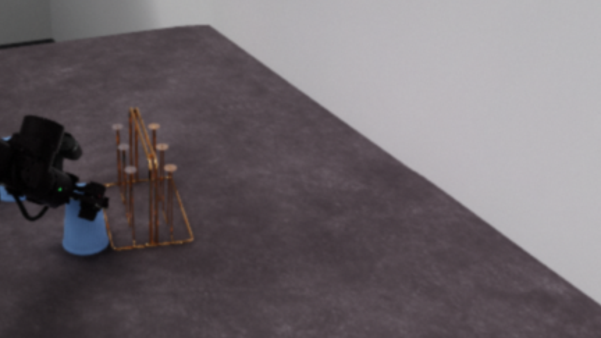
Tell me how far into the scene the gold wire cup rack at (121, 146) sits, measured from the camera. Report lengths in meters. 1.39
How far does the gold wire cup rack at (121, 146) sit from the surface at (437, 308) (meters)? 0.61
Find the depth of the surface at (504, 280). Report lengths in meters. 1.39
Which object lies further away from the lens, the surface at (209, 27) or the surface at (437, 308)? surface at (209, 27)
